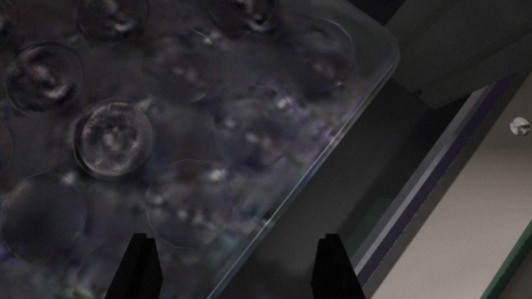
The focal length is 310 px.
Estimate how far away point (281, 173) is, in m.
0.18
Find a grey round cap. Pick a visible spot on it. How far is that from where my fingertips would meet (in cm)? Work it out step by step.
Where the fingertips would meet: at (236, 258), depth ≈ 10.9 cm
Grey round cap: at (117, 148), depth ≈ 18.5 cm
Forward = object depth - fingertip depth = 18.5 - 10.9 = 7.6 cm
Right of the fingertips ≈ -7.1 cm
Down from the fingertips ≈ -3.7 cm
Straight-line distance = √(forward² + right² + down²) = √(7.6² + (-7.1)² + (-3.7)²) = 11.0 cm
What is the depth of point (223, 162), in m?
0.18
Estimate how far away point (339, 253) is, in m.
0.10
